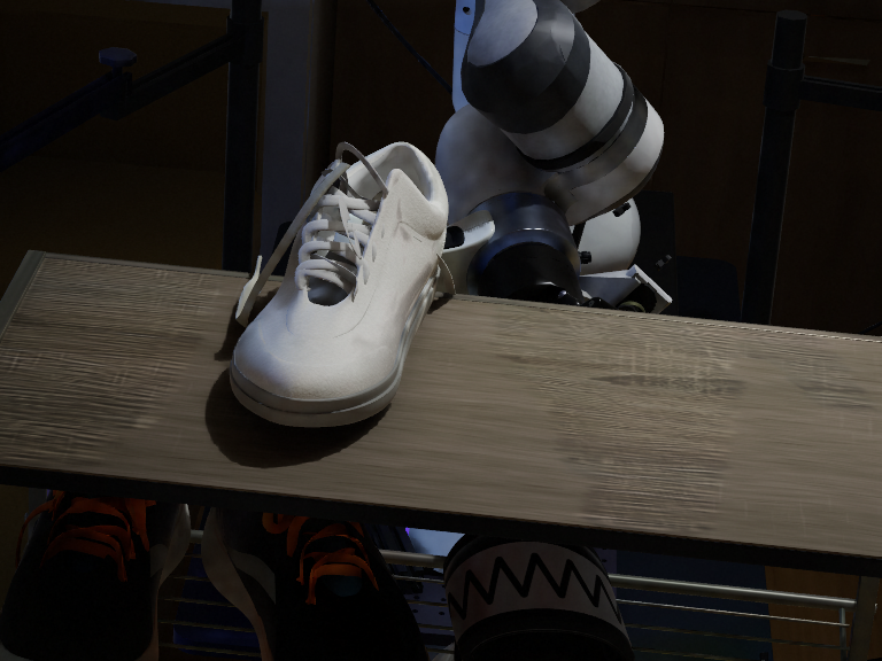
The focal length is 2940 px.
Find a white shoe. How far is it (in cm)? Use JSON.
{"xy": [332, 367], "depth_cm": 185.0}
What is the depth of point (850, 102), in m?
2.996
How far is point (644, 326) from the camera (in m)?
2.052
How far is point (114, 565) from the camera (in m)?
1.969
